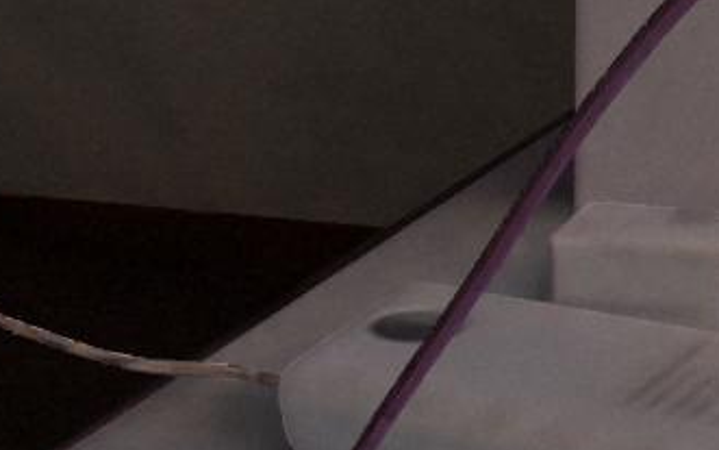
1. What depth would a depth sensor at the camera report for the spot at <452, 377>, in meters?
0.36
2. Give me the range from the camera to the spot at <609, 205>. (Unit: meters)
0.48
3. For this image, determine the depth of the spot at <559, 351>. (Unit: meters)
0.37
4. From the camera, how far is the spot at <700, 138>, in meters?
0.52
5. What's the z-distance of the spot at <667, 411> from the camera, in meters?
0.33
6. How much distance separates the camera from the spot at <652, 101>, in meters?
0.53
